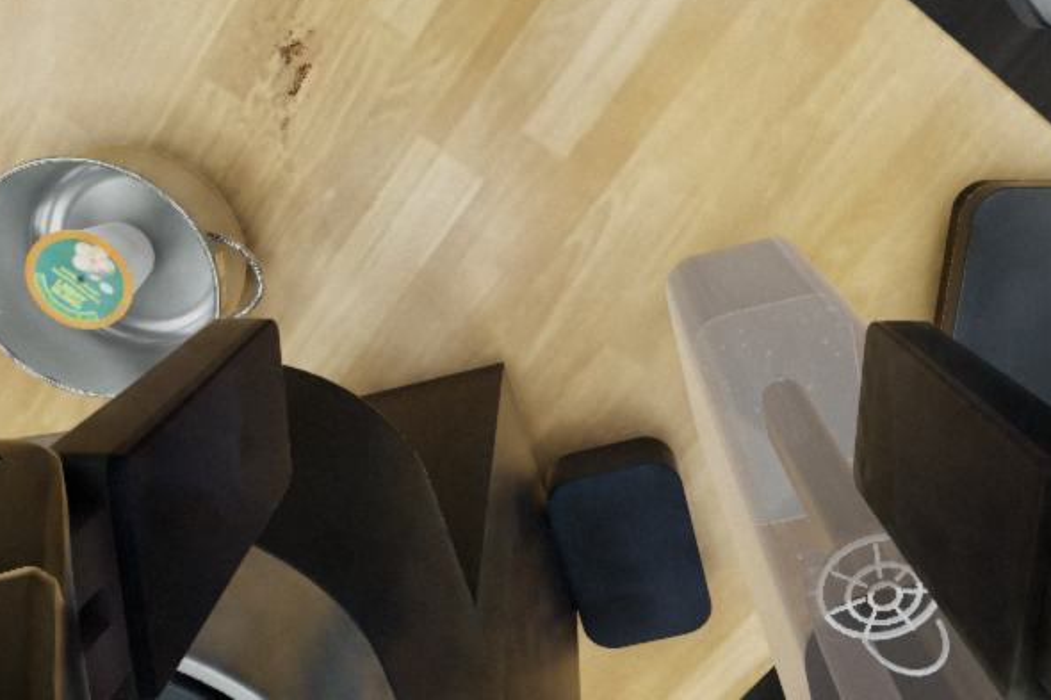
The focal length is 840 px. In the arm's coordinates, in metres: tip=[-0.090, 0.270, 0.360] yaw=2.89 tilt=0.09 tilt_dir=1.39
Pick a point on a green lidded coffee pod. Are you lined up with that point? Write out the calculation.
Green lidded coffee pod: at (59, 264)
Spot straight below the gripper: (554, 82)
Offset right in the picture ≈ -0.238 m
Offset up in the picture ≈ -0.080 m
Picture right, in the arm's axes = (cos(yaw), sin(yaw)) = (cos(2.89), sin(2.89)) = (-0.969, 0.249)
Picture up, in the arm's axes = (-sin(yaw), cos(yaw)) = (-0.249, -0.969)
Move = offset right × picture right + offset up × picture up = -0.238 × (-0.969, 0.249) + (-0.080) × (-0.249, -0.969) = (0.251, 0.018) m
Target = tip + move = (-0.090, 0.270) + (0.251, 0.018) = (0.161, 0.288) m
Length of the move = √(0.251² + 0.018²) = 0.252 m
Lined up (within 0.02 m)? 0.252 ≥ 0.02, so no
